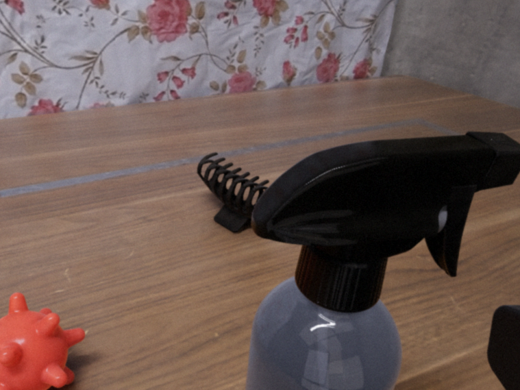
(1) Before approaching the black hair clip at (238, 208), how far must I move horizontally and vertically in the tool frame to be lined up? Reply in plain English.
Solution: Go 3.5 cm right and 5.3 cm down.
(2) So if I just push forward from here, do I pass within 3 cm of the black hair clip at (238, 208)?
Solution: No.
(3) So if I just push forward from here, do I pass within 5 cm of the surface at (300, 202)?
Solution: Yes.
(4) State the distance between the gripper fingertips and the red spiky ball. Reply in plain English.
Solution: About 20.0 cm straight-line.
